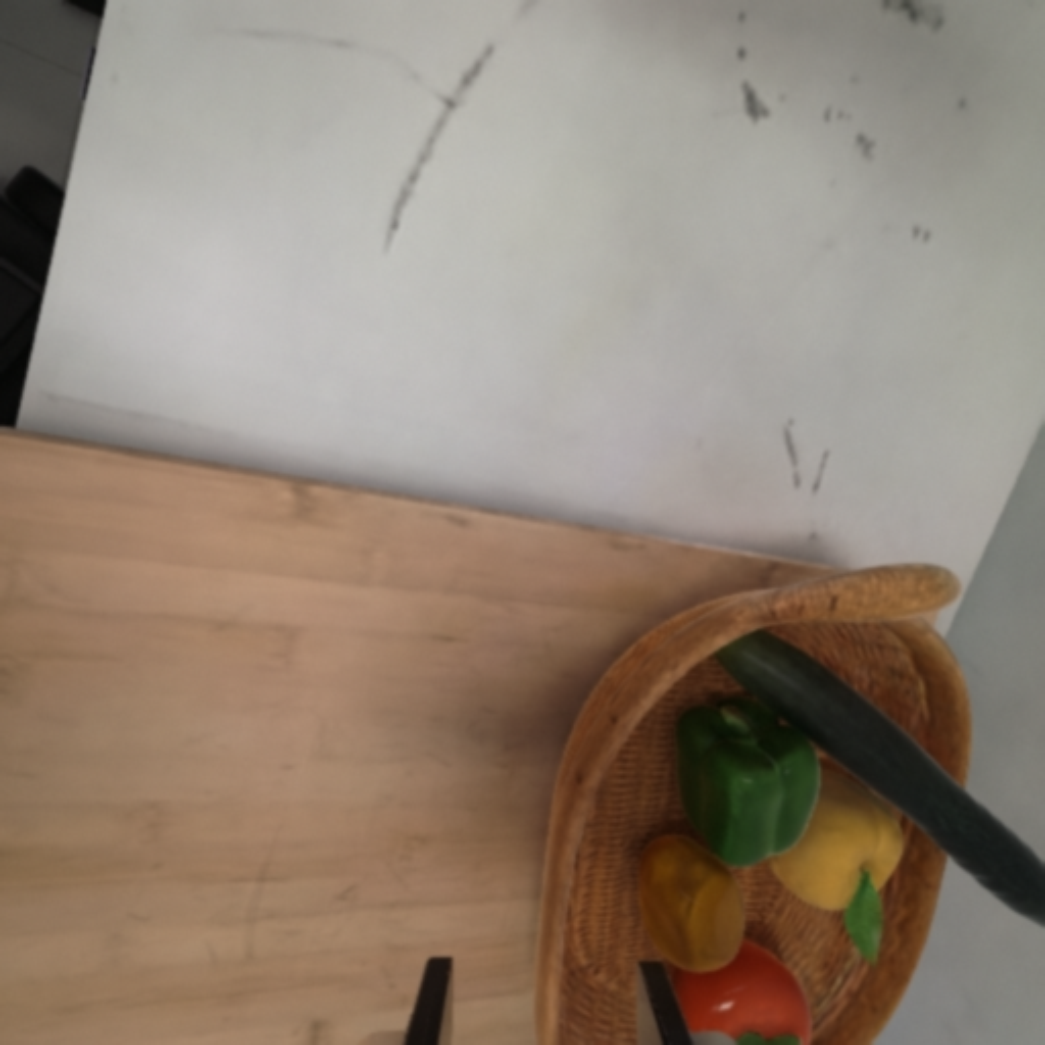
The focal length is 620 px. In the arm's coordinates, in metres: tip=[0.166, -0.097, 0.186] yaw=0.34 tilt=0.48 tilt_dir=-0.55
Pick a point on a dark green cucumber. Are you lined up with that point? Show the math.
Dark green cucumber: at (811, 697)
Going straight down, the gripper lands at: (433, 688)
Error right in the image ≈ 0.192 m
Error up in the image ≈ -0.005 m
Image right, in the arm's axes = (cos(yaw), sin(yaw)) = (cos(0.34), sin(0.34)) = (0.943, 0.333)
Image up, in the arm's axes = (-sin(yaw), cos(yaw)) = (-0.333, 0.943)
Move = error right * image right + error up * image up = 0.192 * (0.943, 0.333) + (-0.005) * (-0.333, 0.943) = (0.183, 0.059) m
New position = tip + move = (0.166, -0.097) + (0.183, 0.059) = (0.349, -0.038) m
Distance to move = sqrt(0.183^2 + 0.059^2) = 0.192 m
Lined up (within 0.02 m)? 0.192 >= 0.02, so no
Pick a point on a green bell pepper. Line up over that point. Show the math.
Green bell pepper: at (764, 794)
Going straight down, the gripper lands at: (433, 688)
Error right in the image ≈ 0.157 m
Error up in the image ≈ -0.048 m
Image right, in the arm's axes = (cos(yaw), sin(yaw)) = (cos(0.34), sin(0.34)) = (0.943, 0.333)
Image up, in the arm's axes = (-sin(yaw), cos(yaw)) = (-0.333, 0.943)
Move = error right * image right + error up * image up = 0.157 * (0.943, 0.333) + (-0.048) * (-0.333, 0.943) = (0.164, 0.007) m
New position = tip + move = (0.166, -0.097) + (0.164, 0.007) = (0.330, -0.090) m
Distance to move = sqrt(0.164^2 + 0.007^2) = 0.164 m
Lined up to begin with (within 0.02 m)? 0.164 >= 0.02, so no
